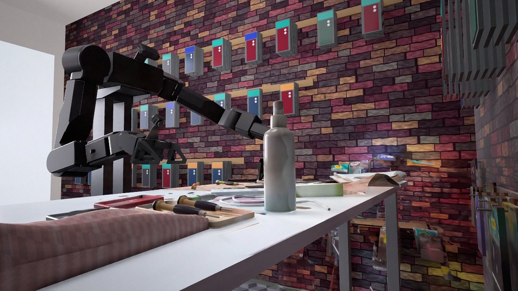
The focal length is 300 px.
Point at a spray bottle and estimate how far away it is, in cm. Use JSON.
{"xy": [277, 190], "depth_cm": 44.9}
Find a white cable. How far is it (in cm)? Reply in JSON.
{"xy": [226, 203], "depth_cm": 54.6}
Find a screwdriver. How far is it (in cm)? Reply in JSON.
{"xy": [197, 205], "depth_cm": 46.0}
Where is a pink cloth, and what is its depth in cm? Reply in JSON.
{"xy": [49, 247], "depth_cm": 19.3}
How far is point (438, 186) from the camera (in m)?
1.584
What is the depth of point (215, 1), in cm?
242.9
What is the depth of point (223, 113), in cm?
151.0
